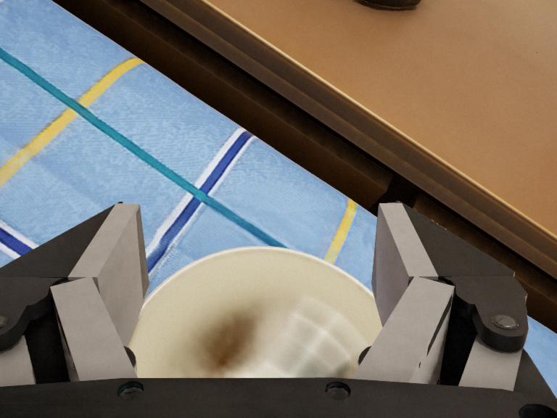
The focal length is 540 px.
Depth of point column 192, row 90 from the viewer (centimetres)?
36.8cm
How far is point column 357, row 271 from where the picture was taken (centimetres)?
30.9cm
Depth-wise, point column 304, row 47 or point column 363, row 329: which comes first?
Point column 363, row 329
In this picture, how far from the camera is point column 194, row 305 (centimetres)?
22.8cm
